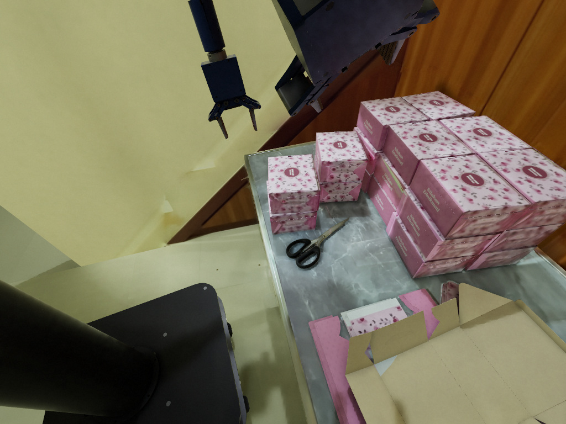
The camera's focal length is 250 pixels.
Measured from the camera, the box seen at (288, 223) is 62.6 centimeters away.
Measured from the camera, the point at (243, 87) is 59.2 centimeters away.
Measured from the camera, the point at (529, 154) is 47.9 centimeters away.
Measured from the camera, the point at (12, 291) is 40.0 centimeters away.
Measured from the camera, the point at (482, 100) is 68.0 centimeters away.
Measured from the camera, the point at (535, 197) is 40.5 centimeters away.
